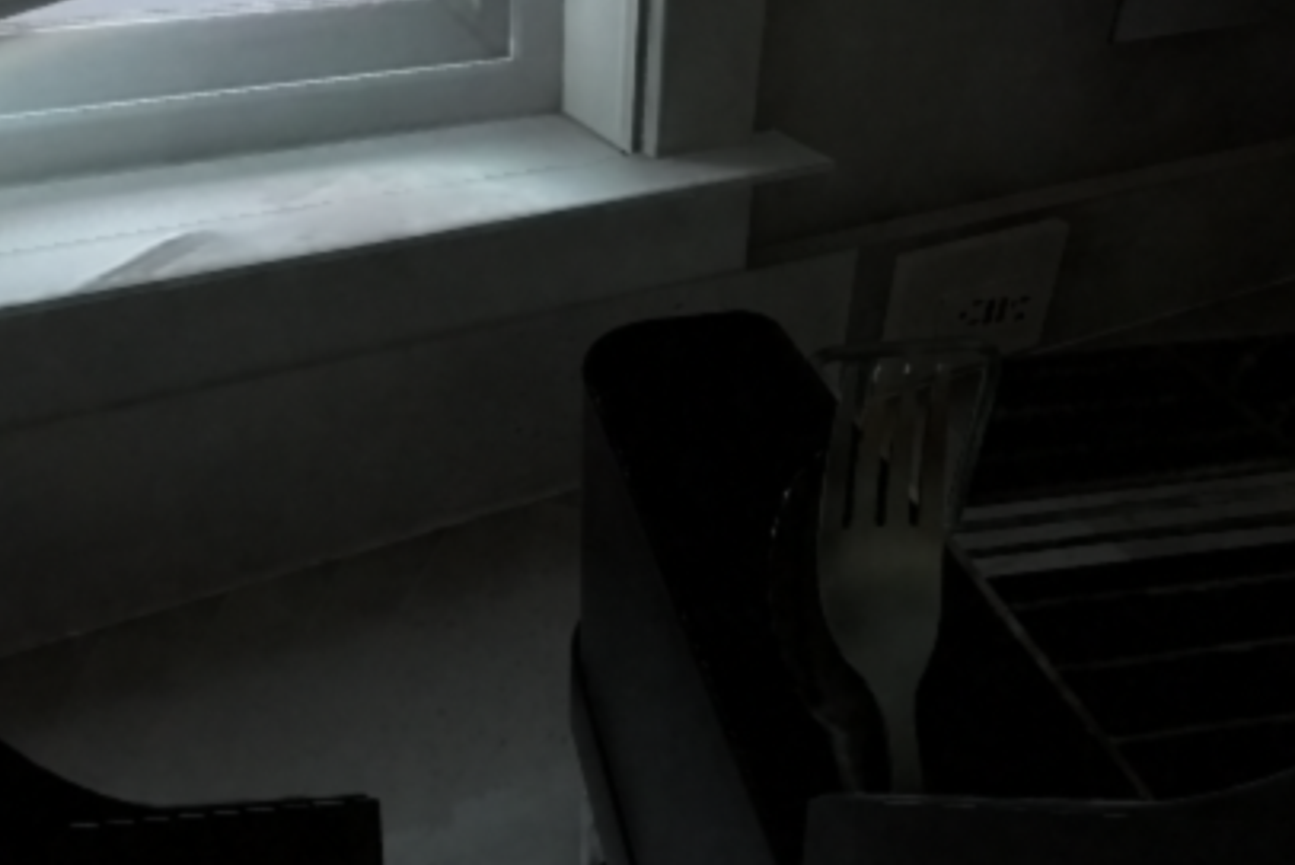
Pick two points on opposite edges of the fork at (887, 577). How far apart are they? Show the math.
Physical size ≈ 2.4 cm
Edges: (816, 575), (940, 580)
Size in the image = √((940 − 816)² + (580 − 575)²) = 124 px
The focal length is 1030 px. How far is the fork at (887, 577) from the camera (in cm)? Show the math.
Depth = focal length × physical size / size in the image = 1030 × 2.4 / 124 = 19.9 cm
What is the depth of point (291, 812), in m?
0.073
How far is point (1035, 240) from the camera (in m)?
0.575
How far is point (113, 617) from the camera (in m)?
0.443
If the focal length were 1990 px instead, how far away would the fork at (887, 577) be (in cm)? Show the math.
Depth = focal length × physical size / size in the image = 1990 × 2.4 / 124 = 38.5 cm
